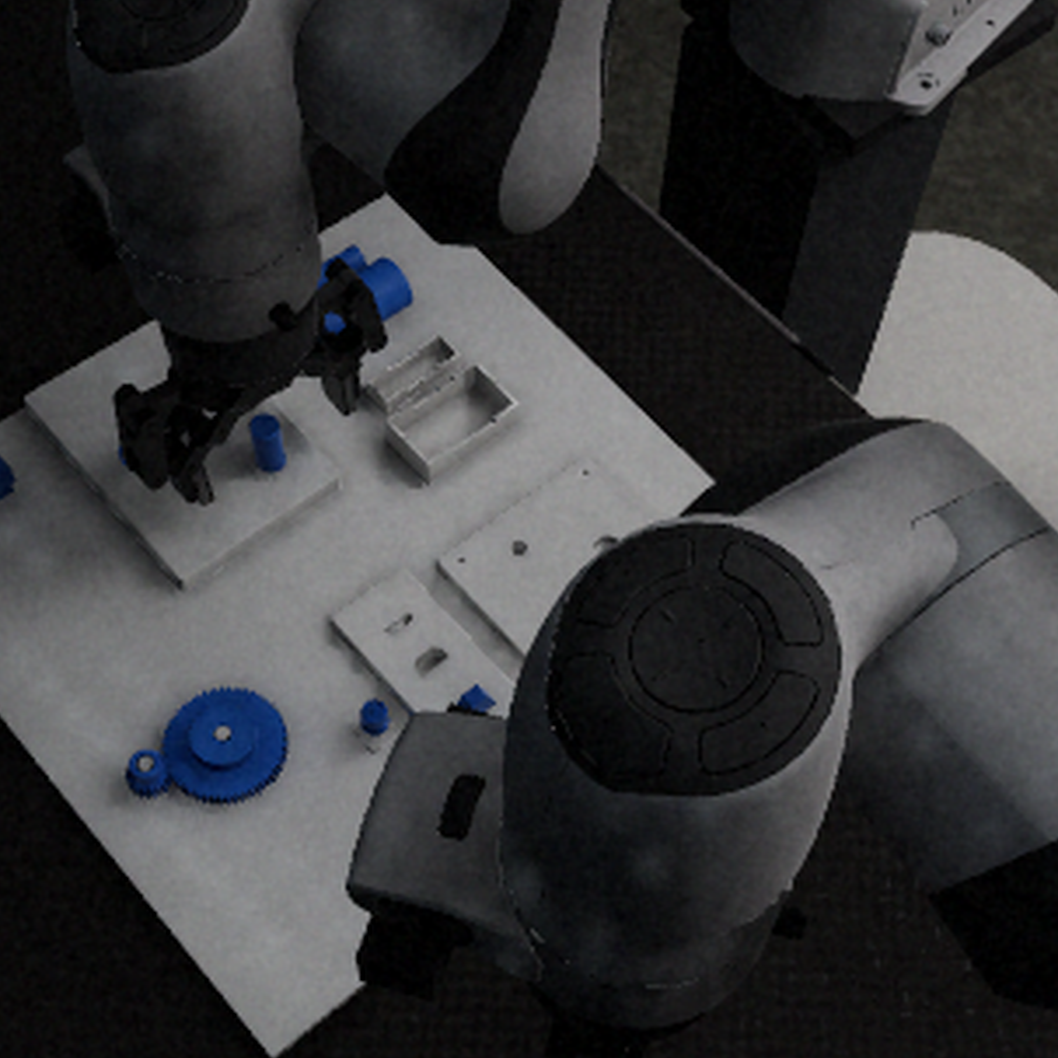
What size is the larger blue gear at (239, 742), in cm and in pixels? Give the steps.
True size ≈ 5.9 cm
Edge pixels: (171, 765), (285, 727)
Apparent size = sqrt((285 - 171)^2 + (765 - 727)^2) = 120 px
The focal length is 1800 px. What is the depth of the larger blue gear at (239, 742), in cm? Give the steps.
Distance from the camera = focal length * true size / apparent size = 1800 * 5.9 / 120 = 88.5 cm
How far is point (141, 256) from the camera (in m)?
0.775
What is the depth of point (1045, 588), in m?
0.479
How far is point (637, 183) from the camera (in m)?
2.191
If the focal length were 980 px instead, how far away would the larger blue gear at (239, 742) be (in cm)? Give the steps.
Distance from the camera = focal length * true size / apparent size = 980 * 5.9 / 120 = 48.2 cm
